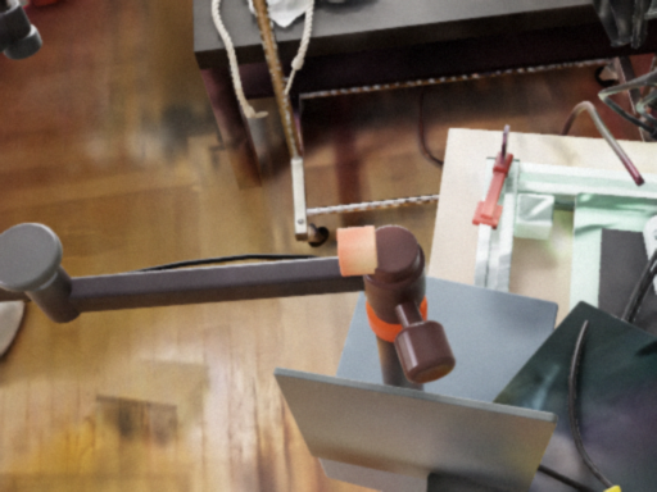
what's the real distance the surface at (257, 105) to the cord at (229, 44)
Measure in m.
I'd say 0.52 m.
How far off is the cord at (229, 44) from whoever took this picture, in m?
1.59 m or so.
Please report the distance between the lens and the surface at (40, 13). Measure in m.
Close to 2.31 m.
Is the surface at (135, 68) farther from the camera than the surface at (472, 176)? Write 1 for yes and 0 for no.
1
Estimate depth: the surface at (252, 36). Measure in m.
The depth is 1.61 m.
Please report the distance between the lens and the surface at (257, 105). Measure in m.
Roughly 2.11 m from the viewpoint.
